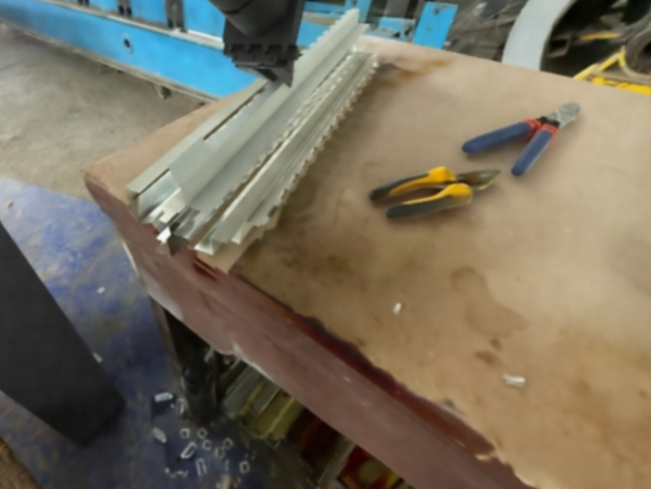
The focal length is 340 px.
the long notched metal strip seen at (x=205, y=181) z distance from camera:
28.1 centimetres
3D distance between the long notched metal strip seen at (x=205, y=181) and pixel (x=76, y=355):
52.9 centimetres
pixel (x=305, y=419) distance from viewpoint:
88.1 centimetres
